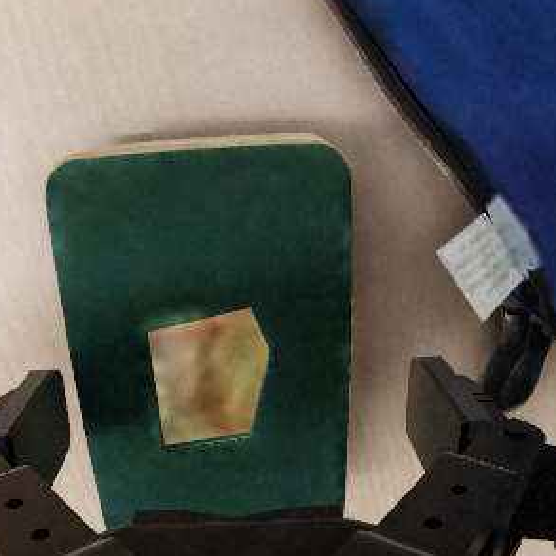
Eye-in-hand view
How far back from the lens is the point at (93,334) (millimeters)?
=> 140
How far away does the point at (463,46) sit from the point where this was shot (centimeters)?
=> 14.2
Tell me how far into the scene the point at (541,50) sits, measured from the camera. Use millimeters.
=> 142
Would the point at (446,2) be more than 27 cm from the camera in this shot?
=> no
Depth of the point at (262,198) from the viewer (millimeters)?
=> 134
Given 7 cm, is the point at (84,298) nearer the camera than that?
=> no
